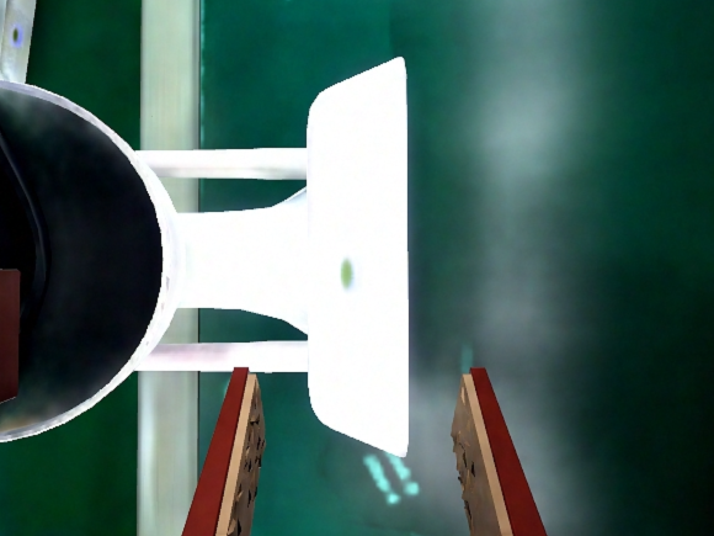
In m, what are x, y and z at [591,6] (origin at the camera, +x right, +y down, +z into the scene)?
(0.114, -0.127, 0.254)

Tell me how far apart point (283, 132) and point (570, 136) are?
0.152 metres

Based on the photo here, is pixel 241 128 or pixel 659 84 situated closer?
pixel 659 84

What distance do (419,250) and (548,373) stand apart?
0.088 metres

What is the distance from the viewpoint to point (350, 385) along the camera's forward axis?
0.114 meters

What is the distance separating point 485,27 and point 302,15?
0.336 ft

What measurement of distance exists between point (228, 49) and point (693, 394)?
0.302 metres

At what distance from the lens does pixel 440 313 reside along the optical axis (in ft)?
0.885

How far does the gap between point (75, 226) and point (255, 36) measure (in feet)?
0.726

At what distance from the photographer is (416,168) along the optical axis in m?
0.274

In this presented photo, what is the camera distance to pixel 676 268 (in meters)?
0.243

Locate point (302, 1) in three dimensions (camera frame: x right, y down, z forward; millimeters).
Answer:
(-31, -151, 292)

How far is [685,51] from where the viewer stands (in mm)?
243

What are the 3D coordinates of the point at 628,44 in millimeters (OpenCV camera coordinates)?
(130, -107, 249)

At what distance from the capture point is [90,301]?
0.123 m

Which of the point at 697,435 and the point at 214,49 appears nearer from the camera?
the point at 697,435

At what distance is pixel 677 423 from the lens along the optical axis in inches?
9.53

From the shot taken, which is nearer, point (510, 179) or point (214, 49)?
point (510, 179)

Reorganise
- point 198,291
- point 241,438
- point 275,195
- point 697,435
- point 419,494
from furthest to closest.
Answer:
point 275,195
point 419,494
point 697,435
point 198,291
point 241,438

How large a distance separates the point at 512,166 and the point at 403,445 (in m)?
0.185

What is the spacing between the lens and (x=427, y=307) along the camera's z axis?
271 mm

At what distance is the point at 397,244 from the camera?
11.3cm

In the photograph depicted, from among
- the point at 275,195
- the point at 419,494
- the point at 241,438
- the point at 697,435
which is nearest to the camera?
the point at 241,438
